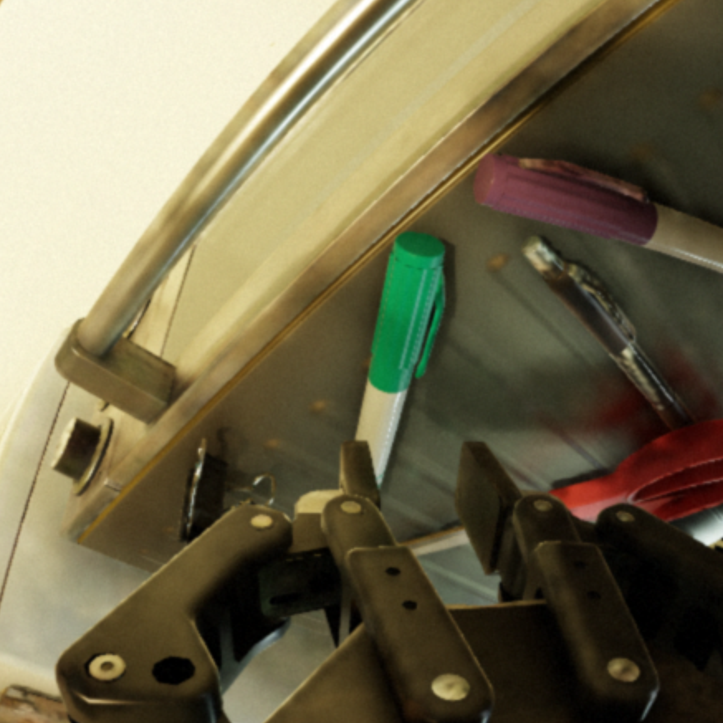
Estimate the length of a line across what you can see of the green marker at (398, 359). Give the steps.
Real span ≈ 1.8 cm
Edge pixels: (372, 354), (426, 365)
Span in the image = √((426 − 372)² + (365 − 354)²) = 55 px
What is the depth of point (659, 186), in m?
0.15
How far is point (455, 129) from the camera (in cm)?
14.6
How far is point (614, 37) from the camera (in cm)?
12.2
